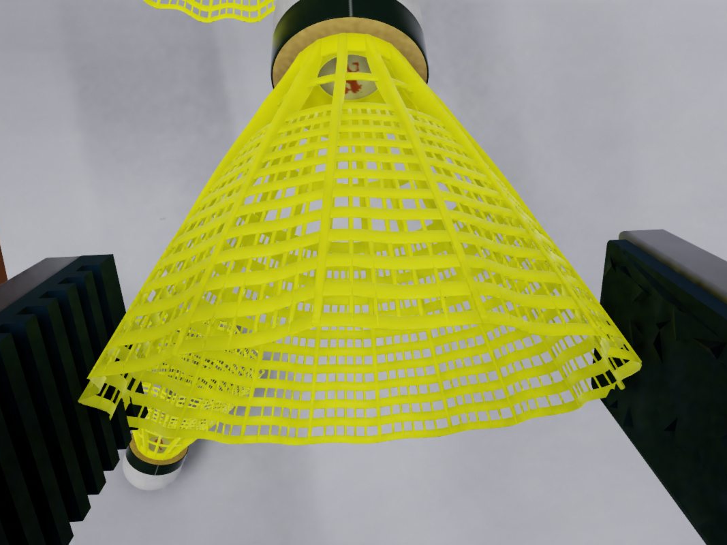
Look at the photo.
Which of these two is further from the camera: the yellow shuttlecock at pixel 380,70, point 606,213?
point 606,213
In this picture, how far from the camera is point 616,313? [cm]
roughly 6.7 cm
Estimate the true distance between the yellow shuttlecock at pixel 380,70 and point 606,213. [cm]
roughly 21.9 cm
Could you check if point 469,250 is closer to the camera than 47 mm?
no
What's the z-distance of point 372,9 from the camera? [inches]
roughly 3.2 in
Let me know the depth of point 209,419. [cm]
roughly 8.6 cm
